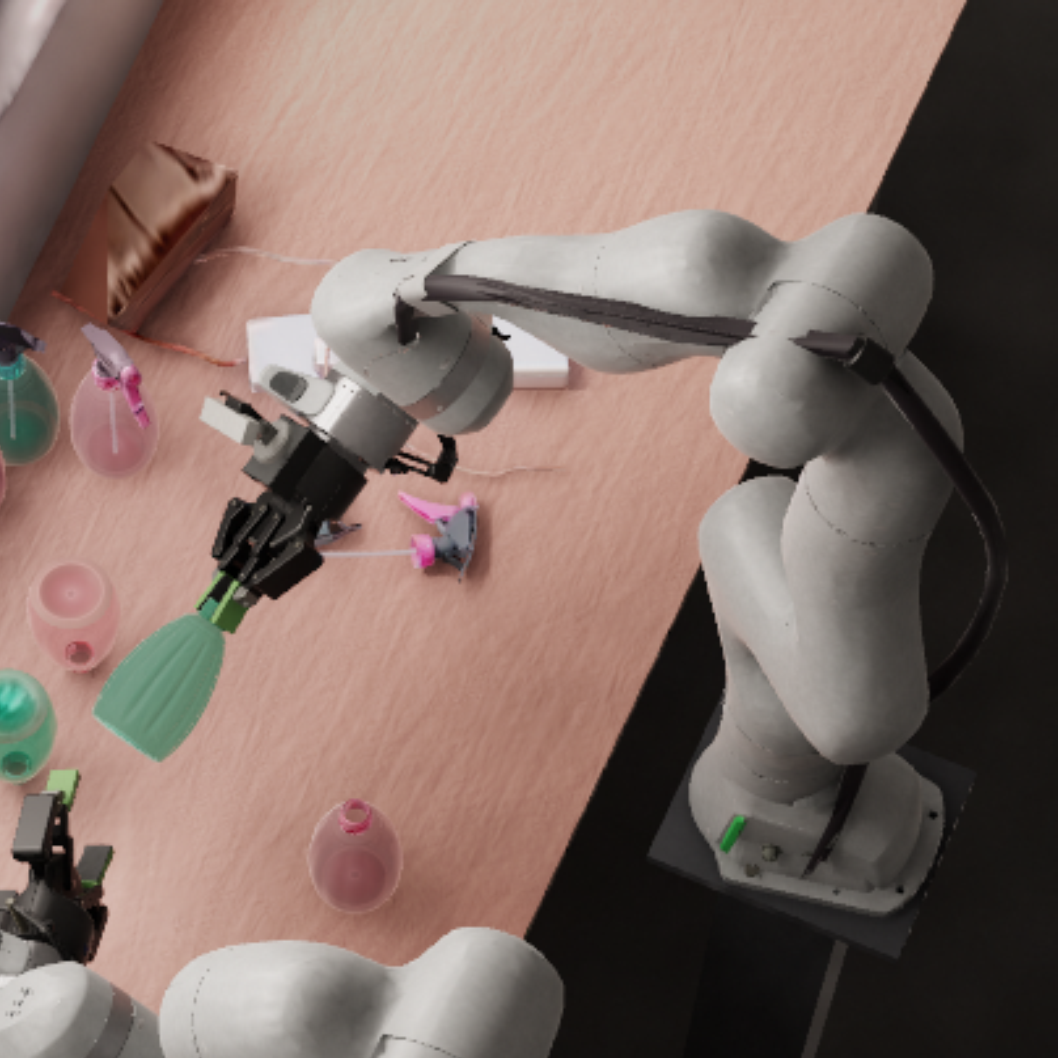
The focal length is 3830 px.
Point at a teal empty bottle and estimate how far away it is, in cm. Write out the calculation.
Location: (132, 708)
Endpoints: (123, 740), (211, 622)
Size in the image = sqrt((211 - 123)^2 + (740 - 622)^2) = 147 px
Physical size: about 12.5 cm
Depth = focal length * physical size / size in the image = 3830 * 12.5 / 147 = 325.7 cm
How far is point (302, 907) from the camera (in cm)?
336.9
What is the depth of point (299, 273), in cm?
368.2
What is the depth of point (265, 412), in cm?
360.9
